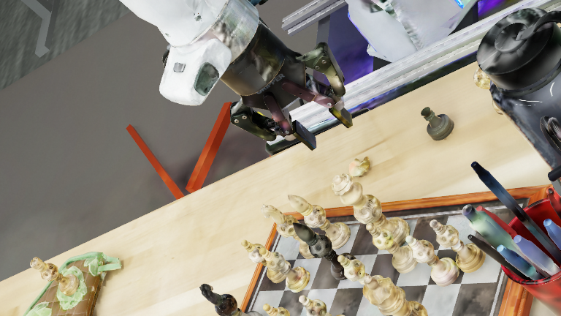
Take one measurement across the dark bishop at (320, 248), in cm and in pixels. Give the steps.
Physical span ≈ 2.5 cm
Opposite edges: (315, 257), (329, 238)
Apparent span = sqrt((329 - 315)^2 + (257 - 238)^2) = 24 px
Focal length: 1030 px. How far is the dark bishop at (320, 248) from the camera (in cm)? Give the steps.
Depth = focal length * physical span / apparent span = 1030 * 2.5 / 24 = 107.3 cm
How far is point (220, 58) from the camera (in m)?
1.035
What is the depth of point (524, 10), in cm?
84.1
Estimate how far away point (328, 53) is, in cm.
109.1
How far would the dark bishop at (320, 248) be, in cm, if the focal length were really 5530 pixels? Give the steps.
Depth = focal length * physical span / apparent span = 5530 * 2.5 / 24 = 576.0 cm
